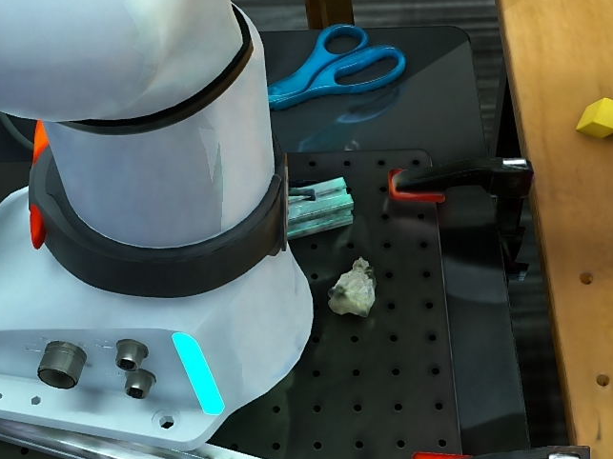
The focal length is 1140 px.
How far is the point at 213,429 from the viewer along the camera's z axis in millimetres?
654

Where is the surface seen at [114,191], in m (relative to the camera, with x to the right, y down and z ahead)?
(-0.089, -0.017, 0.533)

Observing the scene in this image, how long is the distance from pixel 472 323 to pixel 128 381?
24.7cm

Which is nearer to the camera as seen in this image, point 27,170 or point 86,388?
point 86,388

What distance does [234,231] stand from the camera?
57.1cm

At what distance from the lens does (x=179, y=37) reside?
399 millimetres

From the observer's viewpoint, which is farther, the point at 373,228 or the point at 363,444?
the point at 373,228

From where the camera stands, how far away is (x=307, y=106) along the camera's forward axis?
2.933 ft

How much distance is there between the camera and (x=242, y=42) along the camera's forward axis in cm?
47.8

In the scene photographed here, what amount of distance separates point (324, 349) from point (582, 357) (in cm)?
17.0

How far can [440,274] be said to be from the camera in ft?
2.534

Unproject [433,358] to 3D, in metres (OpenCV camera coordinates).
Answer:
(0.082, 0.084, 0.731)

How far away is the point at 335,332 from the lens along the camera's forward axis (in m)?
0.746

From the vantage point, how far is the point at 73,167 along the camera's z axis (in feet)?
1.752

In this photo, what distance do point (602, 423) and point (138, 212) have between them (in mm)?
342

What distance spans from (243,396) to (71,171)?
18.9cm

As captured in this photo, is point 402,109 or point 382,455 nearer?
point 382,455
